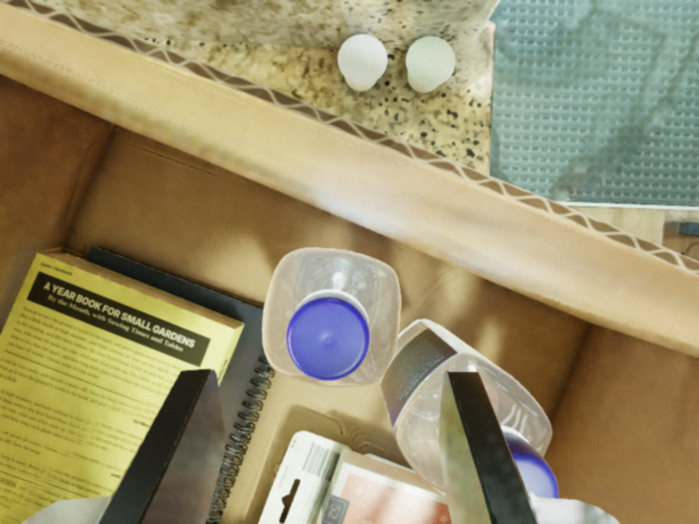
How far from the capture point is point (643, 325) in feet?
0.616

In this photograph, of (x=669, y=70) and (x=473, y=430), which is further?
(x=669, y=70)

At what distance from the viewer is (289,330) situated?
0.496 ft

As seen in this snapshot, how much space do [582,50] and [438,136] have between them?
111.3 centimetres

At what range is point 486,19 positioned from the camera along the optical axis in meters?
0.285

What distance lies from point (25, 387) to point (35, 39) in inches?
10.81

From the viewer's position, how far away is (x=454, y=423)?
0.077 metres

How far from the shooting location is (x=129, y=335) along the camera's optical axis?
28.9 centimetres

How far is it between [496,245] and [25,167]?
0.885ft

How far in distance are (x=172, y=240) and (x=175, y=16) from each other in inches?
6.00

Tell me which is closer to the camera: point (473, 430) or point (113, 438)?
point (473, 430)

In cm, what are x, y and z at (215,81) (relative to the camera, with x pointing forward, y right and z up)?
(7.3, -2.2, 3.0)

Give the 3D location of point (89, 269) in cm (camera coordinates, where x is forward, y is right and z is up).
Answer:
(29.7, -17.4, -0.5)

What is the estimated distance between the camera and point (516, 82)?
117.9cm

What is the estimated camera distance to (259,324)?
12.54 inches

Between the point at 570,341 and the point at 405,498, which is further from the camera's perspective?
the point at 570,341

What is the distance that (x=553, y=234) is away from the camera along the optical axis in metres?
0.087
